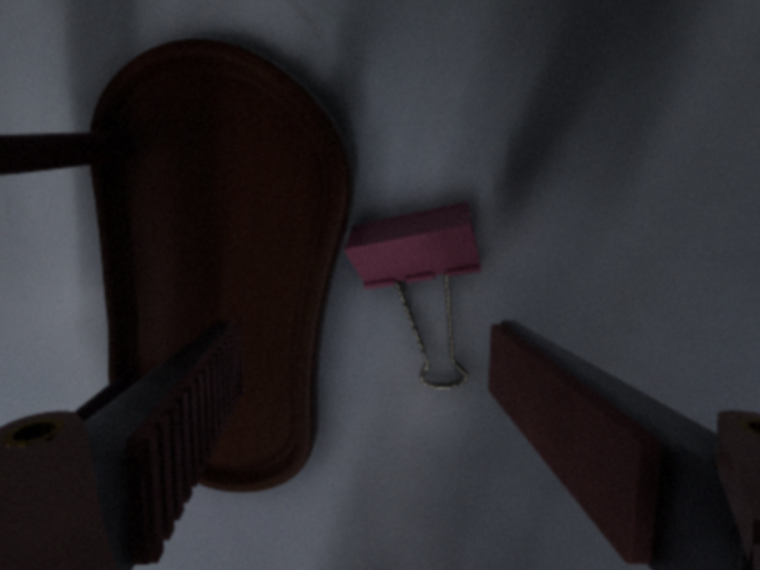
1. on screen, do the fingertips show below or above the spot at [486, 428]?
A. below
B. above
B
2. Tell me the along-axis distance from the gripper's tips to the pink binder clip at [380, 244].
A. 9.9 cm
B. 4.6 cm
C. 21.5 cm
B
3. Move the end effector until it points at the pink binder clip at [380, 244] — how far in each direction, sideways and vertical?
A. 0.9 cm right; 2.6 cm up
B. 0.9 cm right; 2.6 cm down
A
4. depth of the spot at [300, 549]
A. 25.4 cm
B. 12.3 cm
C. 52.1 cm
A
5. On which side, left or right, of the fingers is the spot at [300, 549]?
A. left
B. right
A
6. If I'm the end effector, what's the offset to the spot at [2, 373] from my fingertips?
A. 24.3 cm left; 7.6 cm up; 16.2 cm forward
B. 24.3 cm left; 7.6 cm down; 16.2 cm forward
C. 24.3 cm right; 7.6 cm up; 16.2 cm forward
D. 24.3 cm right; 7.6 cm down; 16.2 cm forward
B
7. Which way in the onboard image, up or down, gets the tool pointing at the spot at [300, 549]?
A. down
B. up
A
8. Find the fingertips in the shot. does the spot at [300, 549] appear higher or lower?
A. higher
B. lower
B
